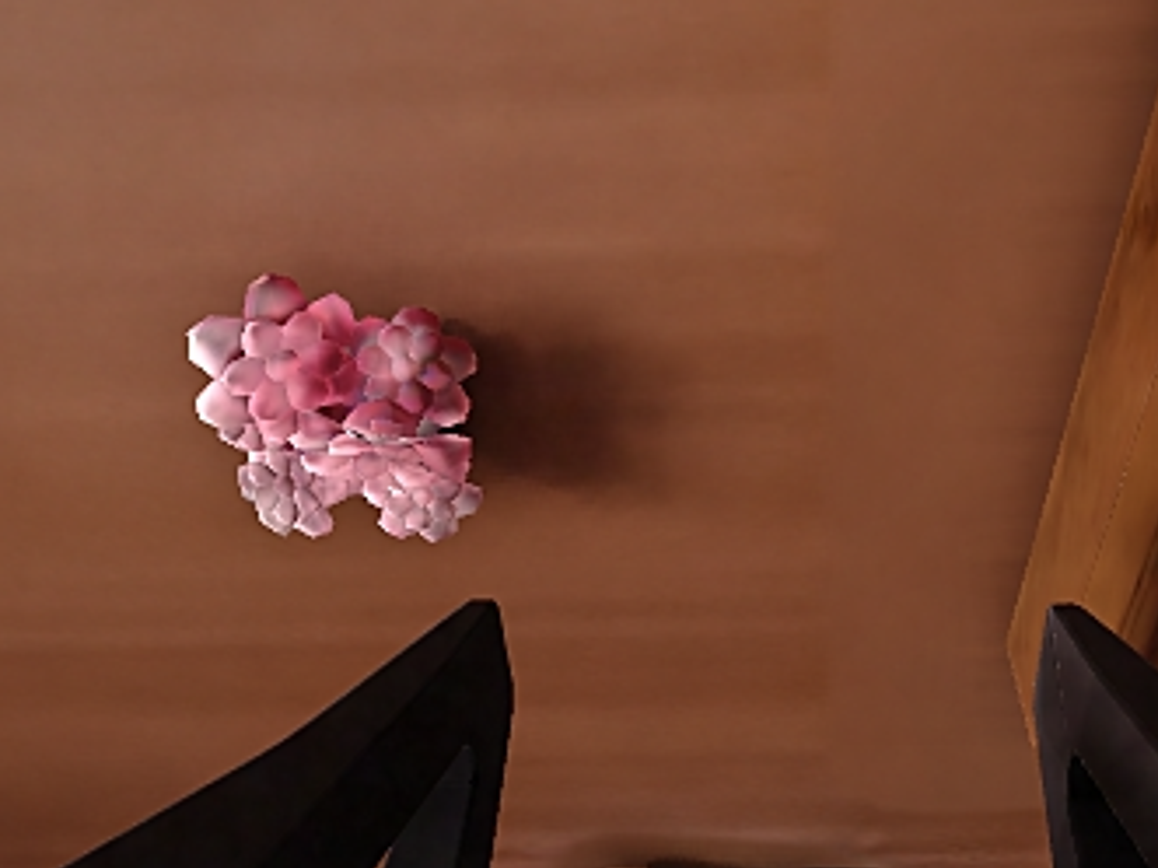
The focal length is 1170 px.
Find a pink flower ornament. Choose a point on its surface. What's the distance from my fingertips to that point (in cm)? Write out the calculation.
Where the fingertips would meet: pixel (769, 648), depth ≈ 11.9 cm
Pink flower ornament: pixel (306, 390), depth ≈ 17.4 cm
Forward = object depth − fingertip depth = 17.4 − 11.9 = 5.5 cm
Right of the fingertips ≈ -6.7 cm
Down from the fingertips ≈ -3.0 cm
Total distance = √(forward² + right² + down²) = √(5.5² + (-6.7)² + (-3.0)²) = 9.2 cm
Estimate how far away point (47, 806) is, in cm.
28.0
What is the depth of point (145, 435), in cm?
21.1
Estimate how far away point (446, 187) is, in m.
0.181
